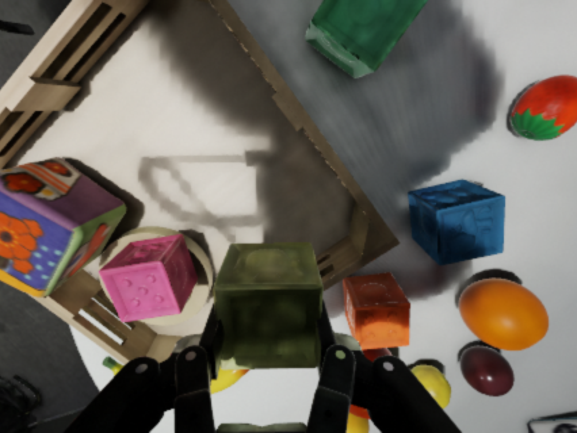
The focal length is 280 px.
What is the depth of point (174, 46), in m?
0.223
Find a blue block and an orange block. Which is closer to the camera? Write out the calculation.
Blue block: at (474, 210), depth ≈ 22.5 cm
Orange block: at (374, 328), depth ≈ 27.4 cm
Depths: 22.5 < 27.4
Closer: blue block
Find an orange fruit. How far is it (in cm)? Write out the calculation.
Position in the image: (500, 318)
Endpoints: (488, 343), (518, 284)
Size in the image = √((518 - 488)² + (343 - 284)²) = 66 px
Actual size ≈ 6.4 cm
Depth = focal length · actual size / size in the image = 280 · 6.4 / 66 = 27.2 cm
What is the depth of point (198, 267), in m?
0.278
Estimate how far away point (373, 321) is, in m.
0.271
